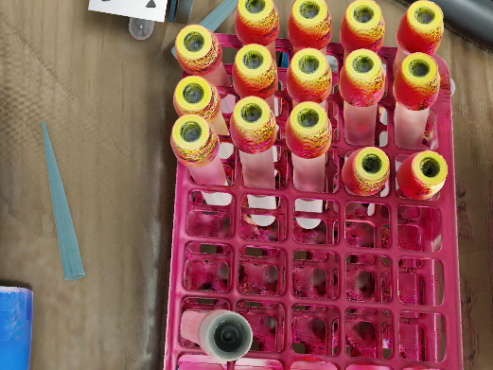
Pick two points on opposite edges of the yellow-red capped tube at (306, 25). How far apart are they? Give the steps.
Real span ≈ 1.6 cm
Edges: (287, 25), (331, 25)
Apparent span = 331 − 287 = 44 px
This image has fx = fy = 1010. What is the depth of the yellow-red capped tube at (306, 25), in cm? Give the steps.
Distance from the camera = focal length × real span / apparent span = 1010 × 1.6 / 44 = 36.7 cm
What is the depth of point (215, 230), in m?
0.440
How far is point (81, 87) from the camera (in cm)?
46.4
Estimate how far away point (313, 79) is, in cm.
35.6
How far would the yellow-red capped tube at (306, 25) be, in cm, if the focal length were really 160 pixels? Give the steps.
Distance from the camera = focal length × real span / apparent span = 160 × 1.6 / 44 = 5.8 cm
